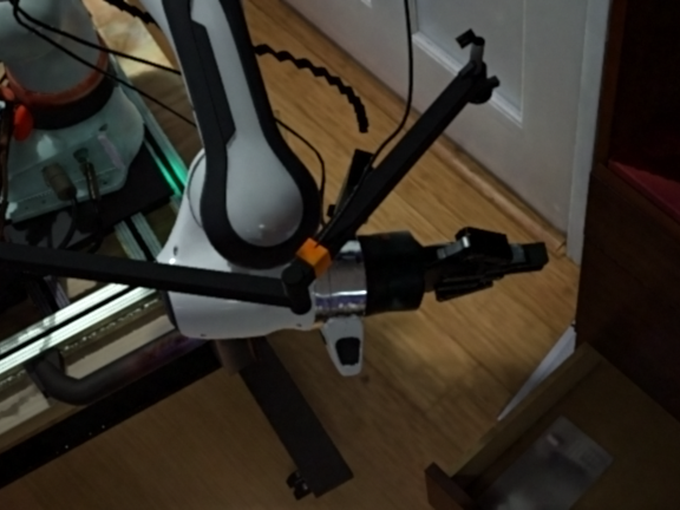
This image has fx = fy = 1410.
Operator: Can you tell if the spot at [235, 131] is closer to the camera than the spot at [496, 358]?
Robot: yep
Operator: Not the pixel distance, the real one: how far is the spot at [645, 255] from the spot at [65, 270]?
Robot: around 0.6 m
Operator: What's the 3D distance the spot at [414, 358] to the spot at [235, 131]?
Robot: around 1.4 m
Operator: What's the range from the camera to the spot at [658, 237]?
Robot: around 1.3 m
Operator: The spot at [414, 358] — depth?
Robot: around 2.5 m
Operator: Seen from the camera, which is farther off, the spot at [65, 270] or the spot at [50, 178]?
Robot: the spot at [50, 178]
